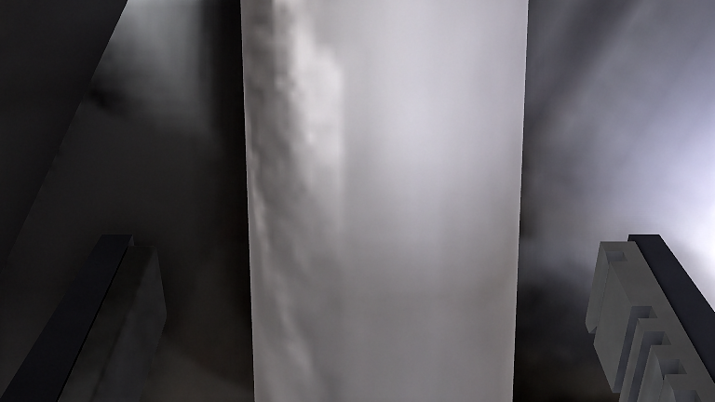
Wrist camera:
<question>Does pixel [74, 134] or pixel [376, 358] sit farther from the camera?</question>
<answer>Pixel [74, 134].</answer>
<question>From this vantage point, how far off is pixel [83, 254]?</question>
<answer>12.5cm.</answer>
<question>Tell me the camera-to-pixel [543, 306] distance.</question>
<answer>11.5cm.</answer>
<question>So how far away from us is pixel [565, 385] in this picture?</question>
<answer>11.6cm.</answer>
